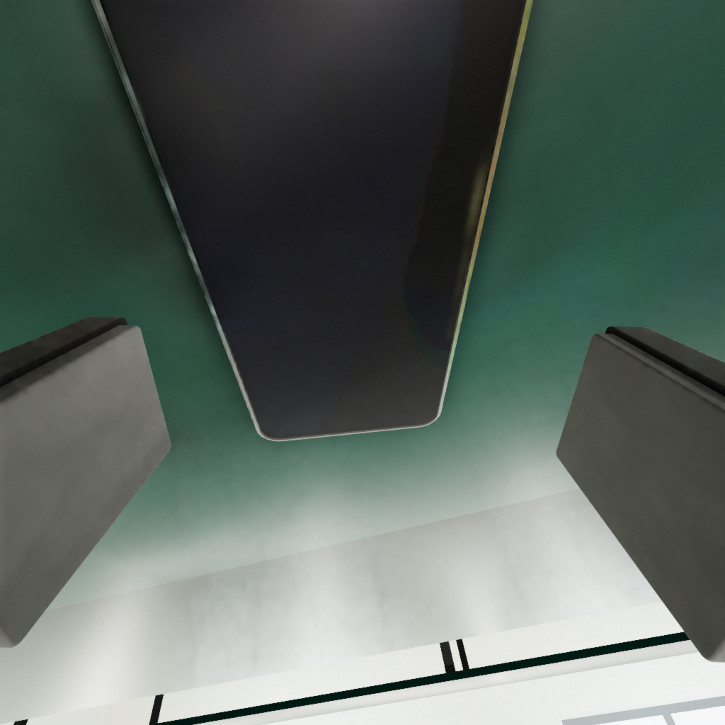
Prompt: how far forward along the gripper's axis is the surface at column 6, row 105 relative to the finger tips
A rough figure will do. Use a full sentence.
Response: For the fingertips to be even with the surface at column 6, row 105, the arm must advance 3cm.

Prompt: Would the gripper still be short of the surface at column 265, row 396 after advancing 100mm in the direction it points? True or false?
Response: false

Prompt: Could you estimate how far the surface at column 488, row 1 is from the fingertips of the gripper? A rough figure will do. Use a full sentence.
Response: Right now, the surface at column 488, row 1 is 7cm from the gripper tips.

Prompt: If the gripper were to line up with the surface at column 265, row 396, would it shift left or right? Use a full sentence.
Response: The surface at column 265, row 396 lies to the gripper's left.

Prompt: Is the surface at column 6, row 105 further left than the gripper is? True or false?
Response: true

